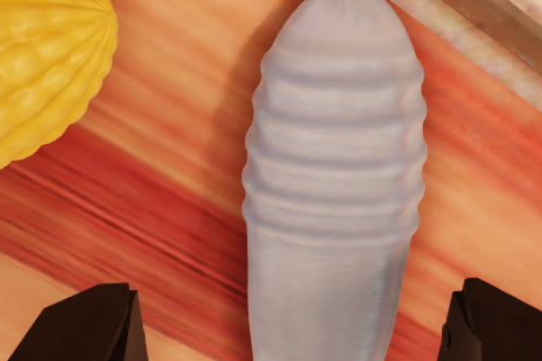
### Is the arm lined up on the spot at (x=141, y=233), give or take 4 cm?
Yes

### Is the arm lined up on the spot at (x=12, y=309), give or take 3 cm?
No

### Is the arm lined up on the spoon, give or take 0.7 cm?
No

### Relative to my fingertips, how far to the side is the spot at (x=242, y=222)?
Left by 0.8 cm

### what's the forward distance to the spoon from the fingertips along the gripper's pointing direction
Approximately 0.7 cm

